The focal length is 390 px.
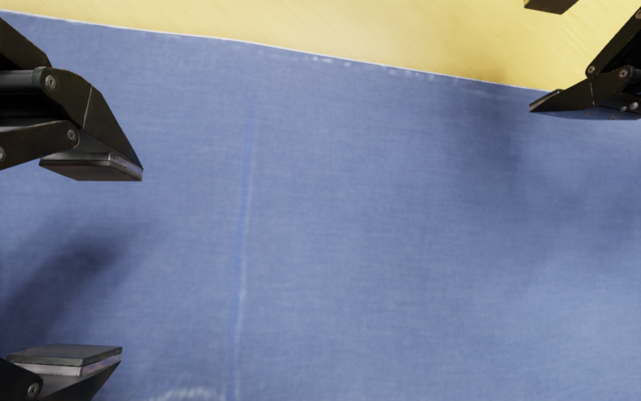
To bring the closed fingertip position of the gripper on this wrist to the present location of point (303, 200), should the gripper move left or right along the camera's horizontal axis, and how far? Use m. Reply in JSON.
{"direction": "right", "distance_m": 0.076}

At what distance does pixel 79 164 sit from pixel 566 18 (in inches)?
13.30

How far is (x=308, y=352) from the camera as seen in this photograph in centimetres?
20.8

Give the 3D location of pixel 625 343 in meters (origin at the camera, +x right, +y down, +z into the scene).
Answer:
(0.195, 0.091, 0.250)

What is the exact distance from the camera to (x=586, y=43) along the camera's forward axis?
29.5cm

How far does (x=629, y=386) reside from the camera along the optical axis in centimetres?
24.2

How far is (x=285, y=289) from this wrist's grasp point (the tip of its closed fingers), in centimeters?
9.1

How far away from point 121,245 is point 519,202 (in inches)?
9.40

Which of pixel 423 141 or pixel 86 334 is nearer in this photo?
pixel 86 334

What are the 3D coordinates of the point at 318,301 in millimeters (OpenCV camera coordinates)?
(-1, 56, 216)

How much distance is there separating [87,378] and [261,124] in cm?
14.9

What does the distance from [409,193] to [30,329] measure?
212mm

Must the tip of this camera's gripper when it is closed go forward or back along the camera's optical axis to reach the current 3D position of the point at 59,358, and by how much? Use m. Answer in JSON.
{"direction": "back", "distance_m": 0.031}

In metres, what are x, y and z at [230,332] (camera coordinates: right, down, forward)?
(-0.046, 0.067, 0.200)

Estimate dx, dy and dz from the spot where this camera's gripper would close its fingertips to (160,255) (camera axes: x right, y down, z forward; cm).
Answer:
(0.1, 0.5, 5.1)

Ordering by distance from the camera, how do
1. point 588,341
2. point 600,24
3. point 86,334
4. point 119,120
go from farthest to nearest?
point 600,24 > point 588,341 > point 119,120 > point 86,334

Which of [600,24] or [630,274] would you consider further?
[600,24]

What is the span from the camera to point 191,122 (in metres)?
0.220

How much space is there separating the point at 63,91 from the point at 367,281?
0.170m

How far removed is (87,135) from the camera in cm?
12.0

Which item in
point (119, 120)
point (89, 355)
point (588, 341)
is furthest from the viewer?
point (588, 341)

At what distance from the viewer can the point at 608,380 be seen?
9.49 inches

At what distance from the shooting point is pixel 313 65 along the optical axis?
0.242 metres

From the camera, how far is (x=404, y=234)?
0.234 meters

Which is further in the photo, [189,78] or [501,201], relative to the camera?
[501,201]

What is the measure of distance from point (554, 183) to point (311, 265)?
0.173 m

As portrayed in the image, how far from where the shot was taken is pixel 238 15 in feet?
0.802
